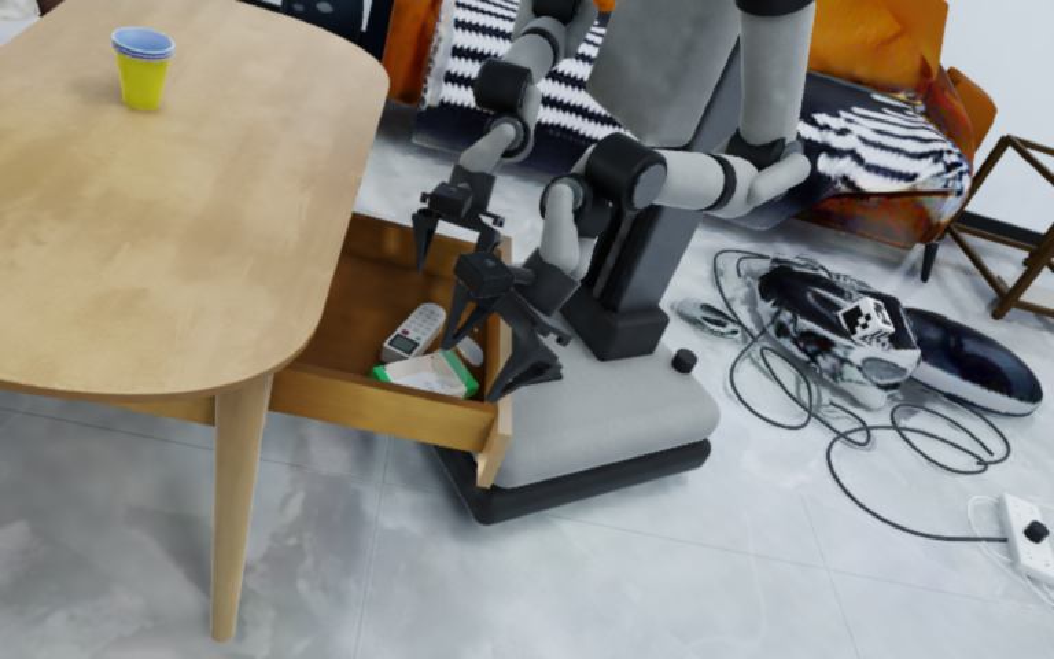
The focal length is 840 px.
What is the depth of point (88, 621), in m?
1.038
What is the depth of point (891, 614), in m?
1.464
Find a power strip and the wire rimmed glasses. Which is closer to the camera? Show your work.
Power strip: at (1034, 541), depth ≈ 169.7 cm
Wire rimmed glasses: at (449, 374), depth ≈ 102.6 cm
Compare the depths: 102.6 < 169.7
Answer: wire rimmed glasses
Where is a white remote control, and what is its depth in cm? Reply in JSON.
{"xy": [417, 338], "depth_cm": 107.2}
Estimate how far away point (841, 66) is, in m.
2.526
